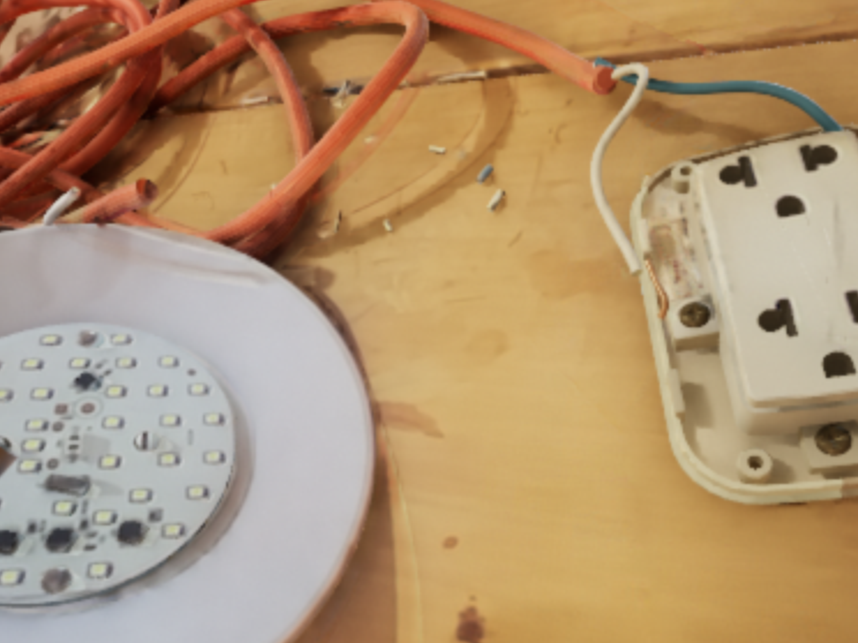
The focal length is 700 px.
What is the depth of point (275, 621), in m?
0.154
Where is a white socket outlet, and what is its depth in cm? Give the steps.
Location: (829, 266)
Opposite edges: (788, 134), (855, 497)
Size in pixels = sqrt((855 - 788)^2 + (497 - 134)^2) = 369 px
Actual size: about 8.4 cm
Depth = focal length * actual size / size in pixels = 700 * 8.4 / 369 = 15.9 cm
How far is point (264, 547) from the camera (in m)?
0.170
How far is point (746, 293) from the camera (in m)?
0.152
